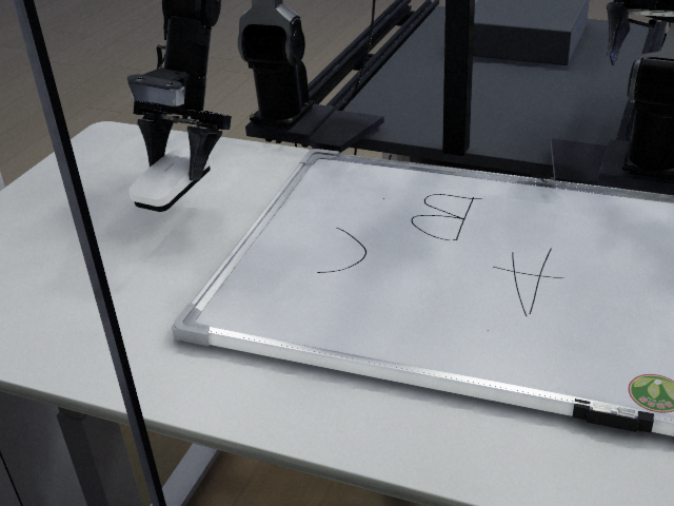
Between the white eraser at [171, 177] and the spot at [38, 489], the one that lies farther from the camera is the spot at [38, 489].
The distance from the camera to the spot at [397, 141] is 140 centimetres.
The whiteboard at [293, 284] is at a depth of 102 centimetres.
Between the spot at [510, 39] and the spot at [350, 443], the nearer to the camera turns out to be the spot at [350, 443].
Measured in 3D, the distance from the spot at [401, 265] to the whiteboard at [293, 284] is 14 centimetres.
